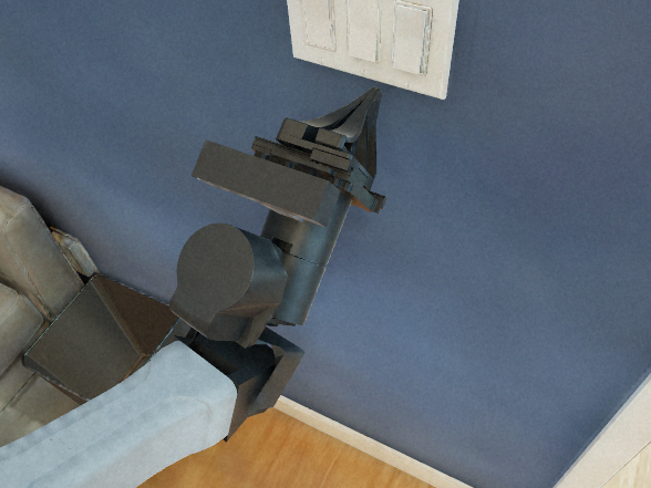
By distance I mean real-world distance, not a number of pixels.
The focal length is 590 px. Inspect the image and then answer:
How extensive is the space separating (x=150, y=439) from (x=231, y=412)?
0.223ft

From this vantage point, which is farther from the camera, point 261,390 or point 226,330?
point 261,390

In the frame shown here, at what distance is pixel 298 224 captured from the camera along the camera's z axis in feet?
1.395

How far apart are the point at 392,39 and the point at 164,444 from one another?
375mm

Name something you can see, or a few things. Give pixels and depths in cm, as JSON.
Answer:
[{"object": "wall light switch", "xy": [441, 2], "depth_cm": 46.7}, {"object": "switch paddle", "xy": [412, 23], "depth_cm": 49.2}]

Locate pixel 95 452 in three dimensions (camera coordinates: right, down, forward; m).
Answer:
(-0.130, 0.118, 0.333)

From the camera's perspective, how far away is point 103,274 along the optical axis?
1397mm

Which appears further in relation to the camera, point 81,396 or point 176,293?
point 81,396

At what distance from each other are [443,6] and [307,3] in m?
0.129

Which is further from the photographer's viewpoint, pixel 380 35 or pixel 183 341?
pixel 380 35

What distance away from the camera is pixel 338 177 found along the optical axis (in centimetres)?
40.4

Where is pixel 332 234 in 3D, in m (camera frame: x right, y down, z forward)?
(0.005, -0.008, 0.438)

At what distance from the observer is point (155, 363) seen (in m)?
0.400

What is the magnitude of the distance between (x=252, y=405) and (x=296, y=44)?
34.7cm

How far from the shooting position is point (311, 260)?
0.430 meters

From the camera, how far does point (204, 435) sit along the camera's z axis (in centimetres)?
40.1

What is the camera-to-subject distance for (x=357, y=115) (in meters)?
0.459

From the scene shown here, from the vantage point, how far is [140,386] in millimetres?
379
